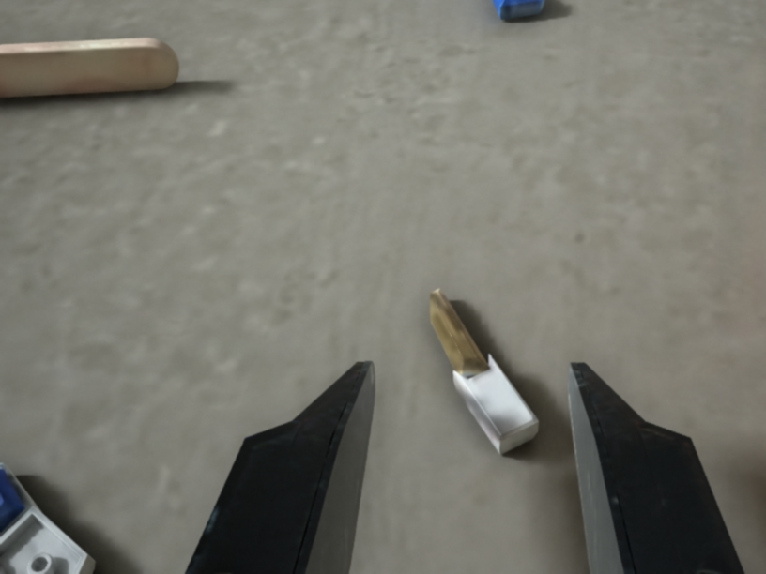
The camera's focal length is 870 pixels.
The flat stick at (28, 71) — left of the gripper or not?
yes

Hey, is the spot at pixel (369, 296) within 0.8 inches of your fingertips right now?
no

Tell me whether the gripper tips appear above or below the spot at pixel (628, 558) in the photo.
In the photo, the gripper tips are above the spot at pixel (628, 558).

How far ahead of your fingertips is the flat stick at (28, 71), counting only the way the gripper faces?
The flat stick at (28, 71): 9.1 centimetres.

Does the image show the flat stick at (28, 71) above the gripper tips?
Yes.

